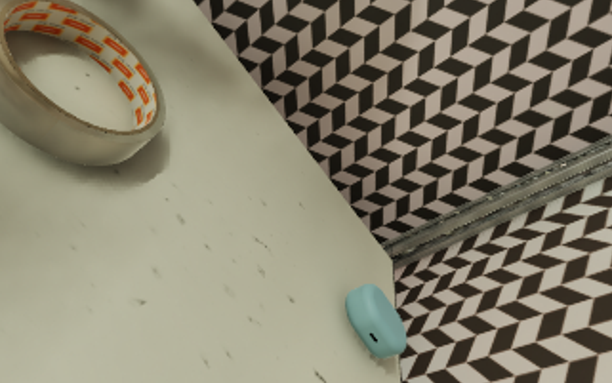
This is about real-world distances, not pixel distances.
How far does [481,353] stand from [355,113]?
11.34 inches

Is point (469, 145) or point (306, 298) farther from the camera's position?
point (469, 145)

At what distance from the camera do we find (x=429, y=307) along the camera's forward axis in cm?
44.9

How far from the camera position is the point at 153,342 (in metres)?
0.163

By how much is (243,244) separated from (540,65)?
387mm

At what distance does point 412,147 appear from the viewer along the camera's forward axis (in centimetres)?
49.1

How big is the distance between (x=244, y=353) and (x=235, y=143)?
16.3 cm

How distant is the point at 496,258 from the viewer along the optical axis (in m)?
0.448

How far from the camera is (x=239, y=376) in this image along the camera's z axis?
0.634 ft

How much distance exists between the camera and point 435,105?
0.464 meters

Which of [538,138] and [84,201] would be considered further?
[538,138]

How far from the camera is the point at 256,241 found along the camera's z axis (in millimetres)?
263

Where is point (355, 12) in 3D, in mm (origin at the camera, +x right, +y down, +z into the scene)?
(55, -206, 430)

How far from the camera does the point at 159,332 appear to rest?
6.57 inches

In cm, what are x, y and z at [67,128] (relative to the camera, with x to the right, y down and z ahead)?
(-10.0, -2.7, 15.2)

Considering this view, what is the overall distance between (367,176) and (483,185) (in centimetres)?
14.4

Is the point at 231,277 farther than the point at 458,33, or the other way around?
the point at 458,33
